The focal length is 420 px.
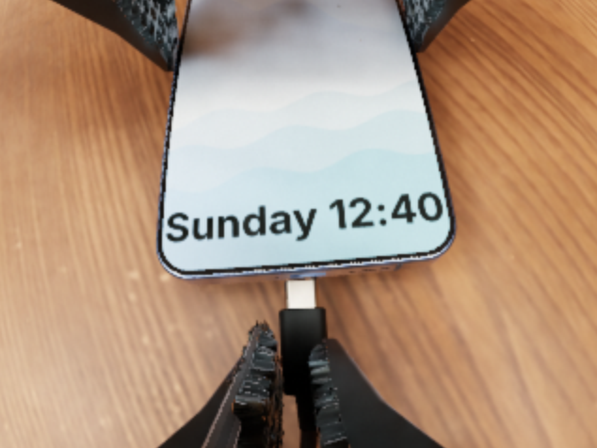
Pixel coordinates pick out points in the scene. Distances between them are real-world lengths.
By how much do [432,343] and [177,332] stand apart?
0.237 feet

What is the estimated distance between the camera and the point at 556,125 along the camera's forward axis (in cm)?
13.1

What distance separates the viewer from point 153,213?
0.422 feet

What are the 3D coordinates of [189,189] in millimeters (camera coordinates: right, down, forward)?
(-28, -9, 106)

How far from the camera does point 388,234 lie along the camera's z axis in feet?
0.322

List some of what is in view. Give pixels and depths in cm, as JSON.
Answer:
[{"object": "phone", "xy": [257, 89], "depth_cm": 11.6}]

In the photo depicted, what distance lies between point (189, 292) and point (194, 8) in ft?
0.316

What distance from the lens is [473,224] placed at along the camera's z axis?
0.394 feet

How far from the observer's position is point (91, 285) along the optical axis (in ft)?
0.399

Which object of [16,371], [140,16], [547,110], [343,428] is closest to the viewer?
[343,428]

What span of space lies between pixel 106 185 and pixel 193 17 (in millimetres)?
65

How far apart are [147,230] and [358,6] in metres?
0.100

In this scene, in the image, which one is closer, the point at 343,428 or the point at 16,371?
the point at 343,428

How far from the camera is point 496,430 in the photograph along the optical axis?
99mm

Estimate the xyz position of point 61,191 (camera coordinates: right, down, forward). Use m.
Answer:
(-0.086, -0.011, 0.134)

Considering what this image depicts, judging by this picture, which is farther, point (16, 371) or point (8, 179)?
point (8, 179)

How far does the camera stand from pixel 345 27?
122 mm

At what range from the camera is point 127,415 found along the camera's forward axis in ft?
0.352
